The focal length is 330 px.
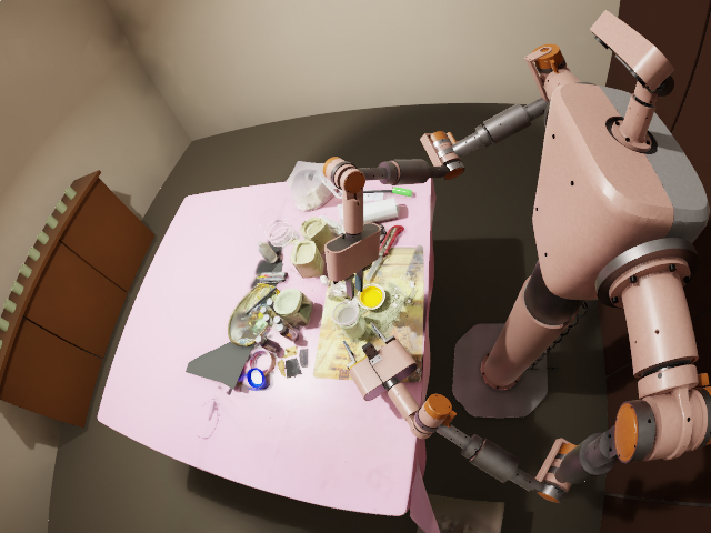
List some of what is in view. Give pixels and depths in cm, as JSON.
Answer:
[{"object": "pale green cast block", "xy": [303, 253], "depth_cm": 101.5}, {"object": "paper towel roll", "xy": [388, 204], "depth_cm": 106.5}, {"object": "red utility knife", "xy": [392, 238], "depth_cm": 104.3}]

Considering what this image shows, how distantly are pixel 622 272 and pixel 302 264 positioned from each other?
83.4 cm

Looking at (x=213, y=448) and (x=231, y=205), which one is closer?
(x=213, y=448)

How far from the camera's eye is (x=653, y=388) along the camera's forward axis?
0.789 feet

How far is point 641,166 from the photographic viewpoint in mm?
298

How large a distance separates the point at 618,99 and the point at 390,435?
0.878 metres

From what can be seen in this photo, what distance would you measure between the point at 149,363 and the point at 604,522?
2.085 m

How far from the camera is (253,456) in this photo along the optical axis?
0.781 metres

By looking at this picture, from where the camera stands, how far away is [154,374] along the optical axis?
99.2cm

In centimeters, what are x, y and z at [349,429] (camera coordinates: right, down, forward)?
(-1.6, 42.3, 77.8)

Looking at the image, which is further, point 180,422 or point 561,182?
point 180,422

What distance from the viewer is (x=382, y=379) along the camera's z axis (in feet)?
2.316

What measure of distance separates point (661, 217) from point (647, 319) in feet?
0.404

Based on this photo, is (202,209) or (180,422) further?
(202,209)

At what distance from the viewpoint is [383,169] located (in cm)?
69.0

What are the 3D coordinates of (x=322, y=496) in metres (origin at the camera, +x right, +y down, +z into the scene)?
(-0.084, 0.591, 0.691)

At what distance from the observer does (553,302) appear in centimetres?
65.3

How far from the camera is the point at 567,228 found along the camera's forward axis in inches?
16.54
